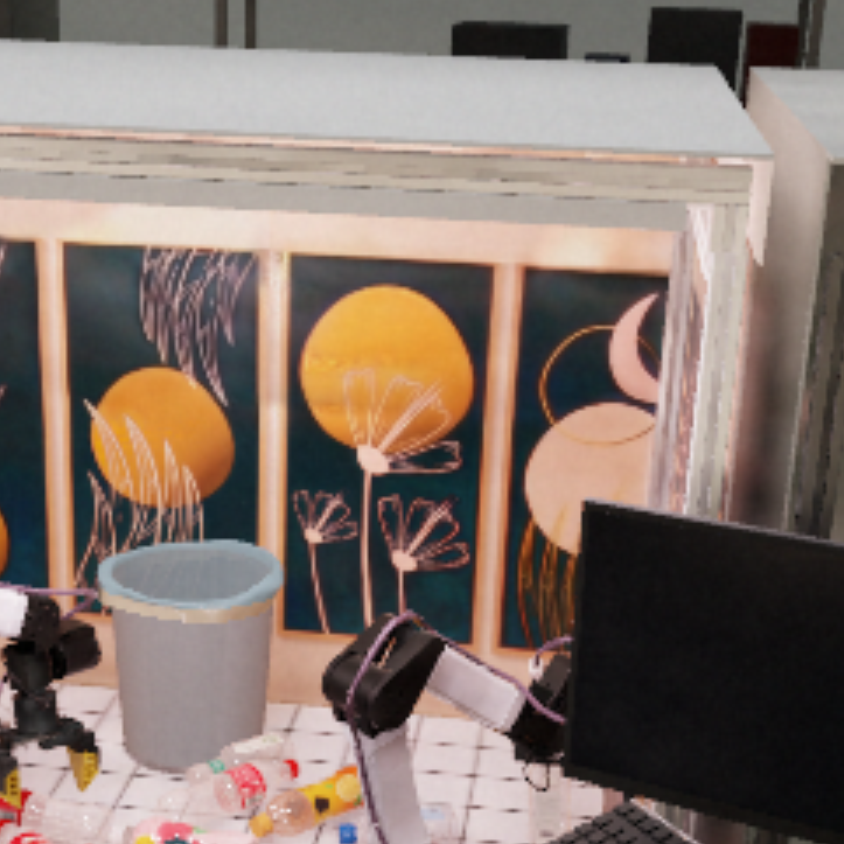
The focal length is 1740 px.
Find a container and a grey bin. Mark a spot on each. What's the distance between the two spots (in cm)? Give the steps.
Container: pixel (138, 579), depth ≈ 266.7 cm
Grey bin: pixel (176, 695), depth ≈ 252.8 cm
Gap across the image ≈ 18.5 cm
Depth gap = 266.7 - 252.8 = 13.9 cm
Distance = √(gap across the image² + depth gap²) = √(18.5² + 13.9²) = 23.1 cm
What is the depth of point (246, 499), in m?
2.77
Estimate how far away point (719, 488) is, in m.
1.56
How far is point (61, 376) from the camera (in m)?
2.75
